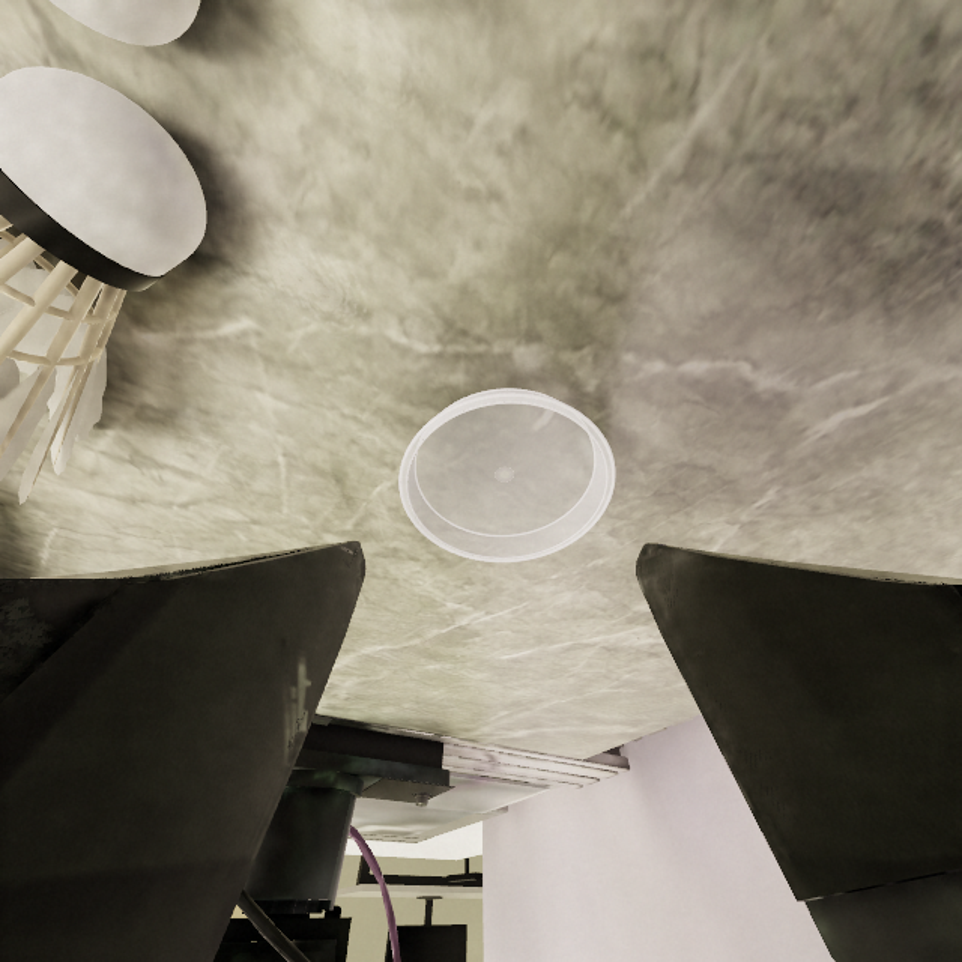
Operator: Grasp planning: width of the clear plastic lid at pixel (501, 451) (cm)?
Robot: Maybe 6.6 cm.
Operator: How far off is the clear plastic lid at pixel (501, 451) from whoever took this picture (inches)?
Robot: Its depth is about 4.4 in.
